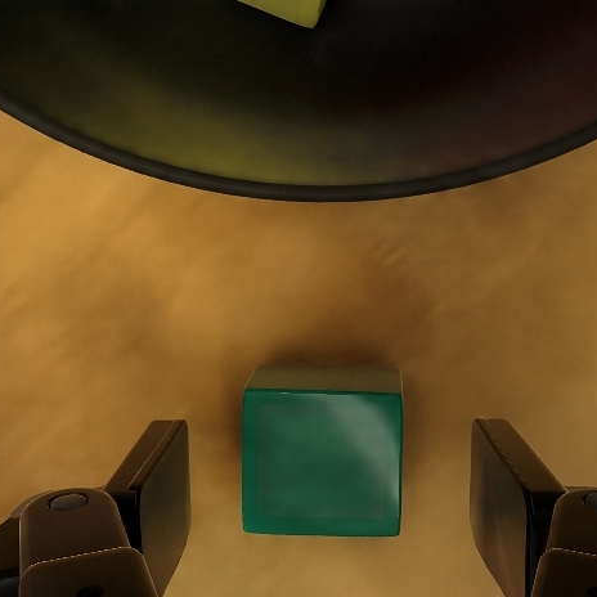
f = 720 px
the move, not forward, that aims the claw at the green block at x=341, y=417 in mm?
It needs 3 mm to the right and 7 mm up.
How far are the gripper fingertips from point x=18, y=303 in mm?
Estimated at 84 mm.
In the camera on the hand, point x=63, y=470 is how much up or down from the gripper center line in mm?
14 mm down.
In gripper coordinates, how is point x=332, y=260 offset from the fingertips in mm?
The move is 1 mm to the right, 37 mm up and 32 mm forward.
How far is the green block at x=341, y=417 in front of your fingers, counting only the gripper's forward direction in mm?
The green block at x=341, y=417: 8 mm.
